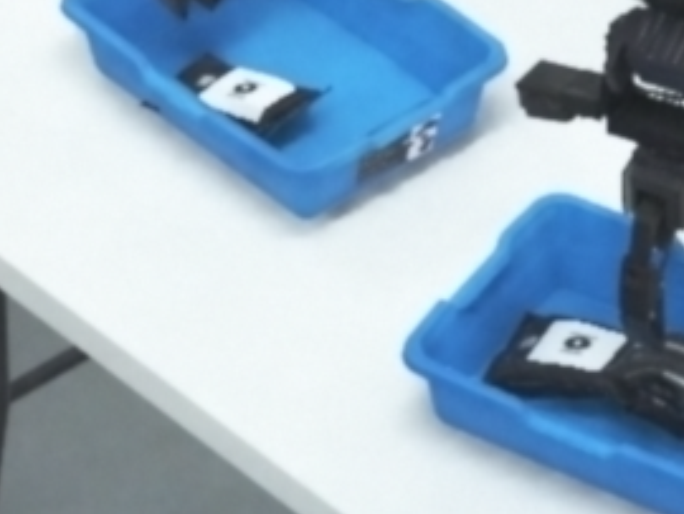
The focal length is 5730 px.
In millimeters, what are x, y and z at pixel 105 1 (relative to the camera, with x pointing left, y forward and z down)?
(196, 4734, -212)

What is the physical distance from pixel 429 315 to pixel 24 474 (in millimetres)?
1180

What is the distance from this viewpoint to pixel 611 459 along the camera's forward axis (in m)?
4.28

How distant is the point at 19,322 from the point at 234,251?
112.0cm

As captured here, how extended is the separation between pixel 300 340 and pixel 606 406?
252 millimetres

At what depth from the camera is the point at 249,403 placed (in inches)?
174.71

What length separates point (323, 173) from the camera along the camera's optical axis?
4536 mm

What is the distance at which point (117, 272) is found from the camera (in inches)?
179.49

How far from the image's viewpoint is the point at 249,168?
461.0 cm

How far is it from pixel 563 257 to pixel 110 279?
14.22 inches

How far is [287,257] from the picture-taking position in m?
4.57

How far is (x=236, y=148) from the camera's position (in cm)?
460.4

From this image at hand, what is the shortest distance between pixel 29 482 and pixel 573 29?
0.95 m

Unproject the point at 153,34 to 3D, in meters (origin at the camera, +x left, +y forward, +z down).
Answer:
(0.158, 4.781, -0.186)

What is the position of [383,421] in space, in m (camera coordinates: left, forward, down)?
(-0.032, 4.420, 0.127)

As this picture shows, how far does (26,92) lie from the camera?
4.74 m

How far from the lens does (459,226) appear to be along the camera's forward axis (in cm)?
459.6
